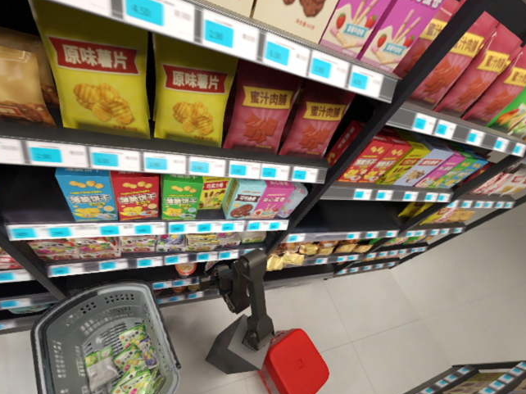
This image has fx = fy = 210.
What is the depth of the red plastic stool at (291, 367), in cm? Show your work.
True size ≈ 32.9 cm
Opposite edges: (259, 377), (322, 359)
Apparent size = √((322 − 259)² + (377 − 359)²) = 66 px
Distance from the camera = focal length × true size / apparent size = 210 × 32.9 / 66 = 104.7 cm
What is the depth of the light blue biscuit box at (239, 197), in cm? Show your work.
True size ≈ 9.8 cm
Opposite edges: (226, 193), (257, 204)
Apparent size = √((257 − 226)² + (204 − 193)²) = 33 px
Distance from the camera = focal length × true size / apparent size = 210 × 9.8 / 33 = 62.4 cm
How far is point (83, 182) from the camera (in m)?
0.44
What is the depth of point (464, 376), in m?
1.41
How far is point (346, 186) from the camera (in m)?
0.69
